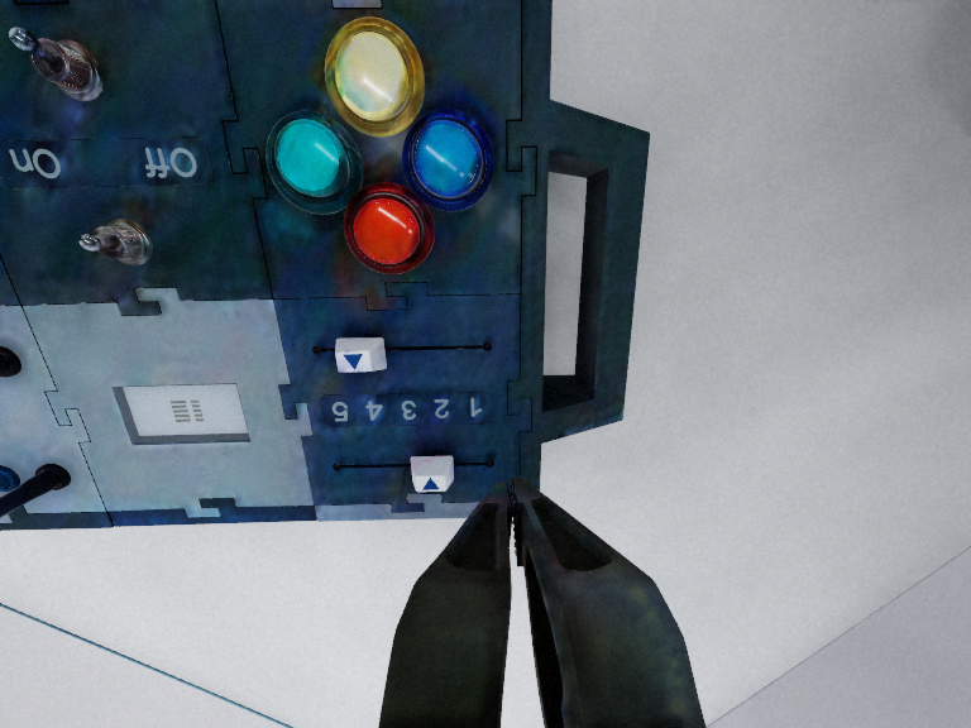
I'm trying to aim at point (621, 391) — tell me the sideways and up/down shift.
2.1 in right and 0.9 in up in the tool frame.
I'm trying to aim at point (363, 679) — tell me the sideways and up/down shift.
4.7 in left and 11.7 in down in the tool frame.
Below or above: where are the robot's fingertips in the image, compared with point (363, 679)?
The robot's fingertips appear above point (363, 679) in the image.
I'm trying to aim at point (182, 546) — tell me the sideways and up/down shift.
9.5 in left and 5.5 in down in the tool frame.
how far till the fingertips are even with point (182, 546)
Close to 4.2 in.
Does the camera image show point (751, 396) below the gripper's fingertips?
No.
